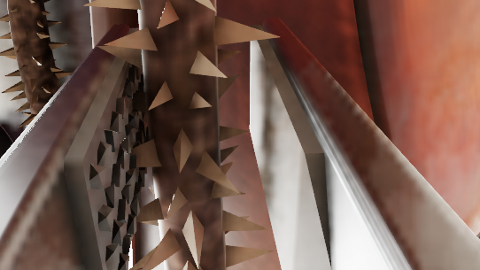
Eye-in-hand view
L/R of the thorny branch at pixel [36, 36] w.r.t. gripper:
Left.
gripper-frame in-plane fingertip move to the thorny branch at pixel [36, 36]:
0.065 m to the left and 0.015 m down.
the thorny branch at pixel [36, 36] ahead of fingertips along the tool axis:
0.082 m.
